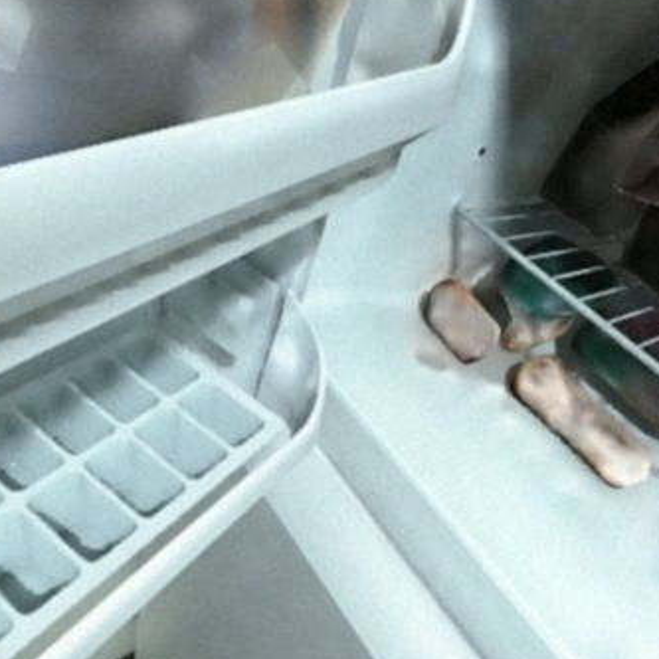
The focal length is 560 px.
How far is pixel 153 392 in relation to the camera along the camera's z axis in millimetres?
313

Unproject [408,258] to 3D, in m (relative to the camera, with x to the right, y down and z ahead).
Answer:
(0.071, -0.057, 0.555)

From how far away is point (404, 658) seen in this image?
351 millimetres

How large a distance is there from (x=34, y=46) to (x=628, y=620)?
1.422ft

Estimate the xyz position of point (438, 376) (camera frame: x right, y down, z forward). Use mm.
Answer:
(94, 50, 508)

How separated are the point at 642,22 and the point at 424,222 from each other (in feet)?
0.744

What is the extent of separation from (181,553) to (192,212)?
0.166 metres

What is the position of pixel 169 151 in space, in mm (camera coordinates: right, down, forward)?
(-30, -30, 107)

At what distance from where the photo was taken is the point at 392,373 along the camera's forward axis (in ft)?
1.618

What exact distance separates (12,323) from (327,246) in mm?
414

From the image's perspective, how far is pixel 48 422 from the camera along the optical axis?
0.300 meters

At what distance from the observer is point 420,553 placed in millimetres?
416

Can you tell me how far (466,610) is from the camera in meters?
0.387

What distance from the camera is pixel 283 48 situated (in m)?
0.184

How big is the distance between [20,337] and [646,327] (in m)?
0.536

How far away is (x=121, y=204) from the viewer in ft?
0.330

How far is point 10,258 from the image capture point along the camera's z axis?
85 millimetres
